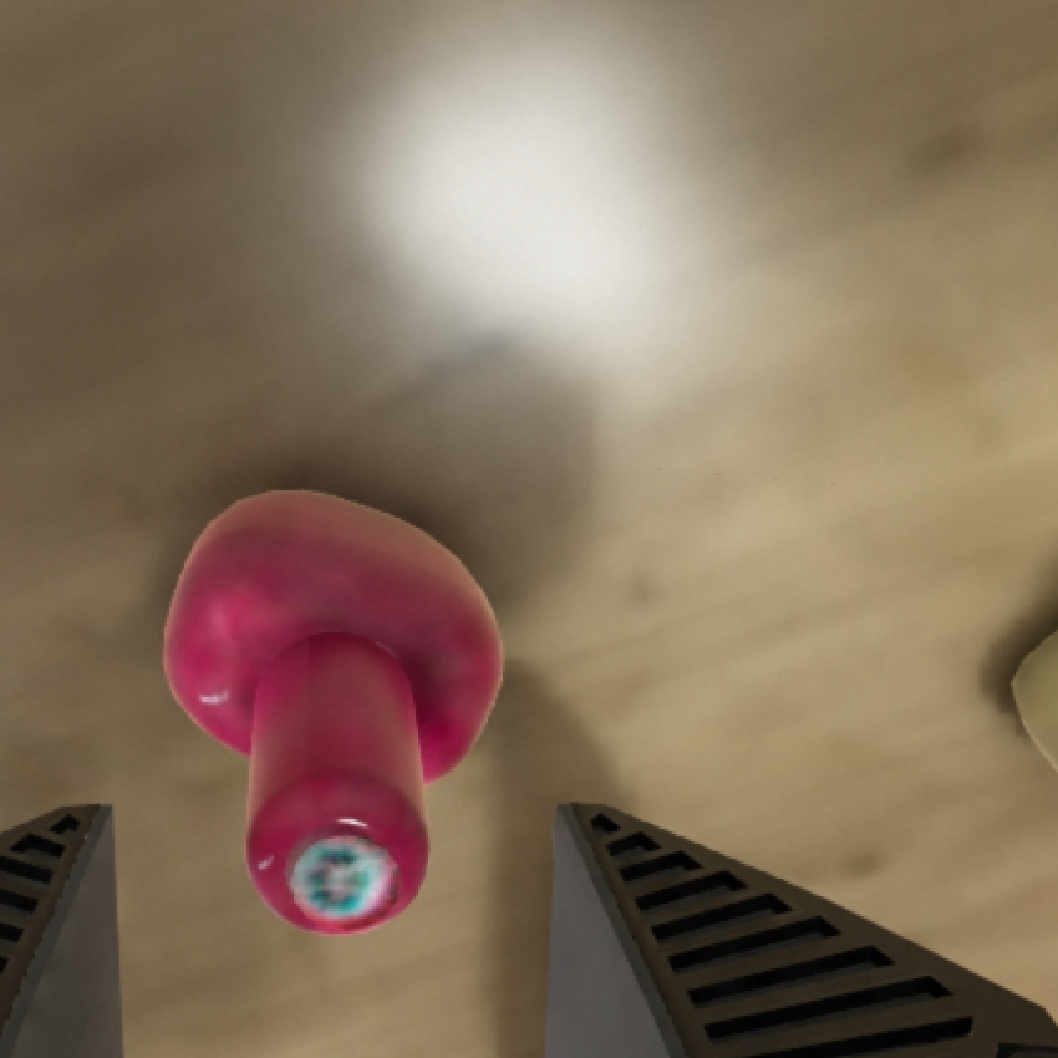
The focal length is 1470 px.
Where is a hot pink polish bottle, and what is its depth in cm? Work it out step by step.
Location: (429, 596)
Edges: (169, 607), (502, 659)
Span in pixels = √((502 − 169)² + (659 − 607)²) = 337 px
Physical span ≈ 3.9 cm
Distance from the camera = focal length × physical span / span in pixels = 1470 × 3.9 / 337 = 17.0 cm
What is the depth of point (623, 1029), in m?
0.10
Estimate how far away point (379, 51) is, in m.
0.17
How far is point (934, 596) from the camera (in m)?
0.20
